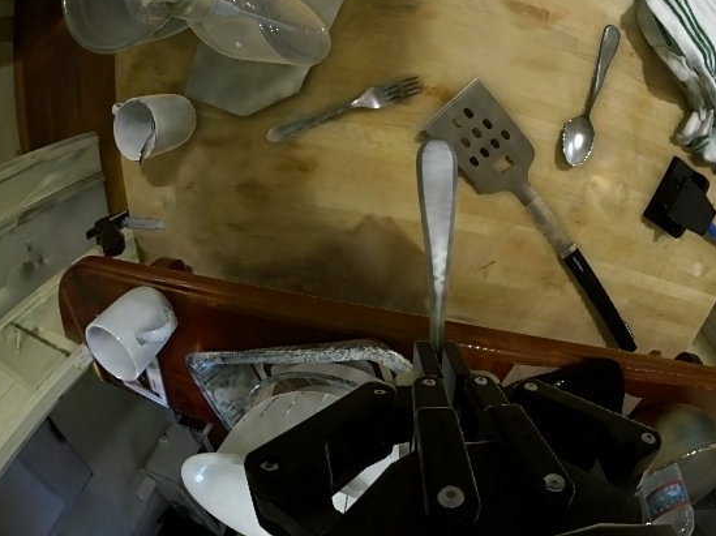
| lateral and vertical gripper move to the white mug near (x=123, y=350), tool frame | Left 34 cm; down 10 cm. |
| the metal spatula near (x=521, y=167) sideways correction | Right 15 cm. |
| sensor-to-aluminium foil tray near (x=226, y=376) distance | 41 cm. |
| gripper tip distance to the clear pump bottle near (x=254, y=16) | 26 cm. |
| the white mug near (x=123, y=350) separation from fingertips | 40 cm. |
